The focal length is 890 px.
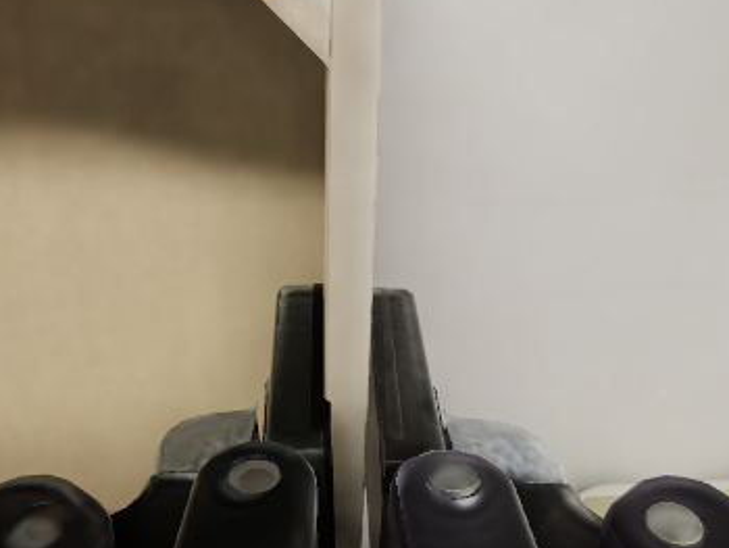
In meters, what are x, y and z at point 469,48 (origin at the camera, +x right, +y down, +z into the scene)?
(0.019, -0.041, 0.161)

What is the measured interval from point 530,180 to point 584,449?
0.067 meters

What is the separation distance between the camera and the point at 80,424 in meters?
0.172

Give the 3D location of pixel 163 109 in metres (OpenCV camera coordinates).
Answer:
(-0.033, -0.027, 0.141)

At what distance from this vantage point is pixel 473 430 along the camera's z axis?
0.324 ft

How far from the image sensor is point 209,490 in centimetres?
8.1

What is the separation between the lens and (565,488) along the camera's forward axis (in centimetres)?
9.2

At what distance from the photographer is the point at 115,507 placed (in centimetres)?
18.2

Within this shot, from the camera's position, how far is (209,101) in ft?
0.463

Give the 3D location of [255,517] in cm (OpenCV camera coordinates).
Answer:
(-1.0, 2.1, 7.8)

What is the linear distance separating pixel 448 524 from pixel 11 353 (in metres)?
0.112

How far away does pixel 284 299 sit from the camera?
4.70 inches

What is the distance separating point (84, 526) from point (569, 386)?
13.7 centimetres

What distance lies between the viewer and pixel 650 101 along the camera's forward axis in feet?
0.551

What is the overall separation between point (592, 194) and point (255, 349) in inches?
2.83

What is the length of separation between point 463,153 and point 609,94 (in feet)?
0.094

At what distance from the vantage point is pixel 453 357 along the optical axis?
191 millimetres

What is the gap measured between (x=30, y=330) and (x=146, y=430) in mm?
30
